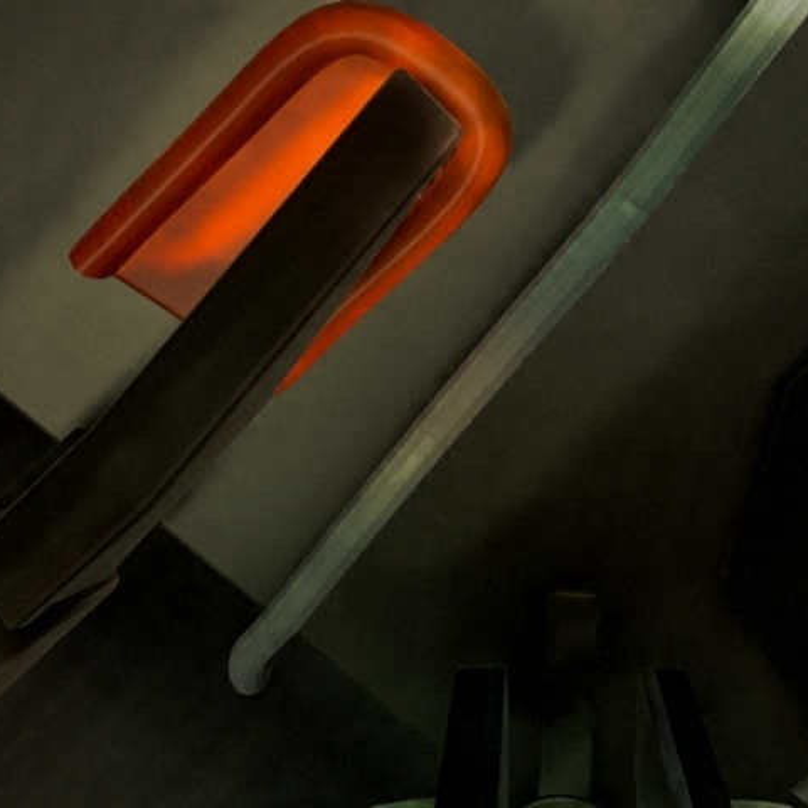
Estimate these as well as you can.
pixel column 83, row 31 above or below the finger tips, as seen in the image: Above.
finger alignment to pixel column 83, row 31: 6 centimeters to the left, then 9 centimeters up.
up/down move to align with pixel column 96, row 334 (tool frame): 5 centimeters up.
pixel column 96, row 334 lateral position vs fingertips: 6 centimeters to the left.
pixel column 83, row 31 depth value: 14 centimeters.
